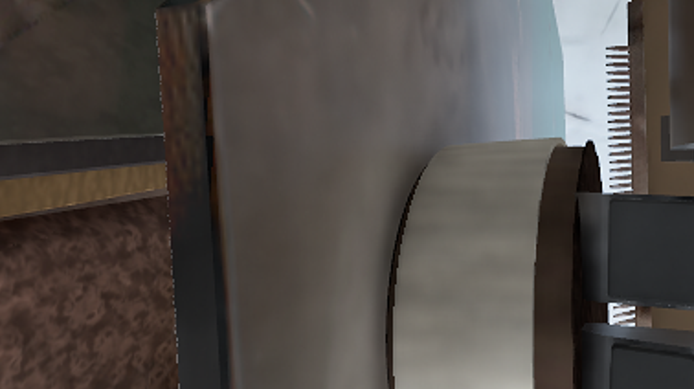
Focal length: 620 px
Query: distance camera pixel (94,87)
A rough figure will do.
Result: 0.34 metres from the camera.
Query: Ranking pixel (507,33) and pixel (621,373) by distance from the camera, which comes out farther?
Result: That would be pixel (507,33).
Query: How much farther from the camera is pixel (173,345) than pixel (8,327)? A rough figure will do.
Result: It's 0.11 metres deeper.
